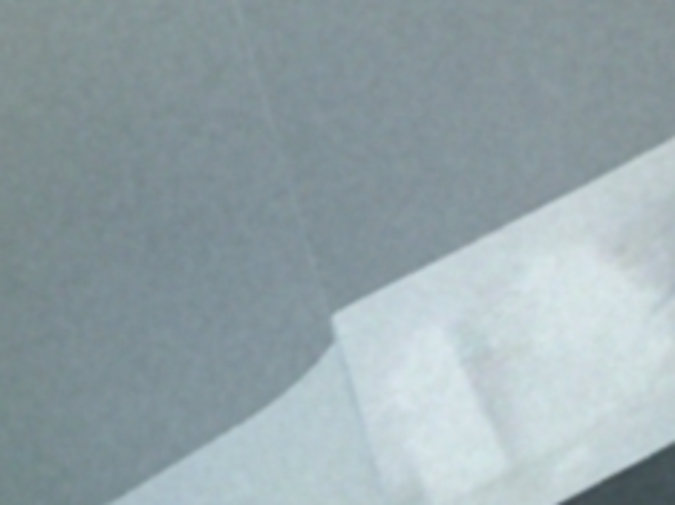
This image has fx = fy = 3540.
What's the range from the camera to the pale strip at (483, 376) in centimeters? 91.7
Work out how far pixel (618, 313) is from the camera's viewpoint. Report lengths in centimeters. 92.5
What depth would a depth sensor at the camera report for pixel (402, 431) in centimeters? 91.9
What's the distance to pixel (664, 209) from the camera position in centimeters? 89.9
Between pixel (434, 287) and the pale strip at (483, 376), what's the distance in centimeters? 5.0
